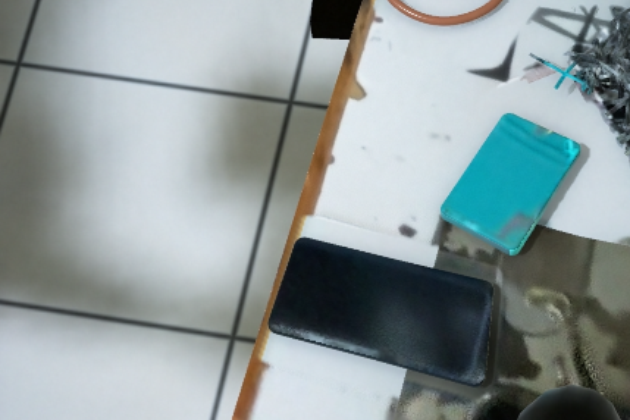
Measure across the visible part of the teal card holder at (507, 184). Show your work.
Actual size: about 7.0 cm
Edge pixels: (474, 158), (549, 205)
Size in the image = sqrt((549 - 474)^2 + (205 - 158)^2) = 89 px
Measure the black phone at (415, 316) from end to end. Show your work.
Actual size: about 16.2 cm
Edge pixels: (282, 280), (488, 336)
Size in the image = sqrt((488 - 282)^2 + (336 - 280)^2) = 213 px
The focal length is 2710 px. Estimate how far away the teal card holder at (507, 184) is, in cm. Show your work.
Distance from the camera = focal length * actual size / size in the image = 2710 * 7.0 / 89 = 213.1 cm
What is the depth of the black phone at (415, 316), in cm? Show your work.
Distance from the camera = focal length * actual size / size in the image = 2710 * 16.2 / 213 = 206.1 cm
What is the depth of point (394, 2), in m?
2.17
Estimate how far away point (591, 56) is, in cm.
212.4
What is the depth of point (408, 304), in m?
2.02
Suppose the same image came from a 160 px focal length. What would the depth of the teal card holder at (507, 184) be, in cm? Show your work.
Distance from the camera = focal length * actual size / size in the image = 160 * 7.0 / 89 = 12.6 cm
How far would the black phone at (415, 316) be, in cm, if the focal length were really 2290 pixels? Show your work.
Distance from the camera = focal length * actual size / size in the image = 2290 * 16.2 / 213 = 174.2 cm
